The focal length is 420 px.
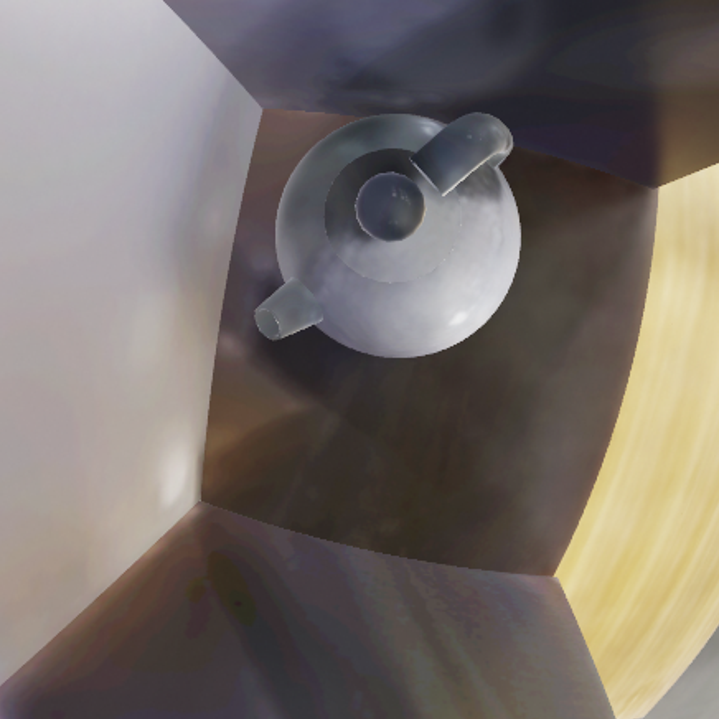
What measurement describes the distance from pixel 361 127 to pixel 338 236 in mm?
52

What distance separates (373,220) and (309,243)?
4.0 centimetres

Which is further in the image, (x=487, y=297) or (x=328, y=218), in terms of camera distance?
(x=487, y=297)

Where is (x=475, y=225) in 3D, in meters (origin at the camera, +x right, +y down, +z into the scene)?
(0.045, -0.051, 0.151)

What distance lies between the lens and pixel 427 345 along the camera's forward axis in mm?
188

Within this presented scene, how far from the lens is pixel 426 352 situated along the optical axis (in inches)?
7.83

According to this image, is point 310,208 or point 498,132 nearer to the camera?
point 498,132

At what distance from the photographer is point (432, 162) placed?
4.89 inches

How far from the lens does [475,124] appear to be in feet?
0.392

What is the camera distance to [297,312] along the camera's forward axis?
0.169 metres

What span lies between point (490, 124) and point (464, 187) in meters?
0.029

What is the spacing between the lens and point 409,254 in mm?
149

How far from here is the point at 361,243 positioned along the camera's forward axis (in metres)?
0.151

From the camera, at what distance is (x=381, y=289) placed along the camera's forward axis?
158mm

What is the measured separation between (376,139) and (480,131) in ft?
0.154

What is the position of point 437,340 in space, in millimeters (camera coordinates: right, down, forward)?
(35, -8, 184)
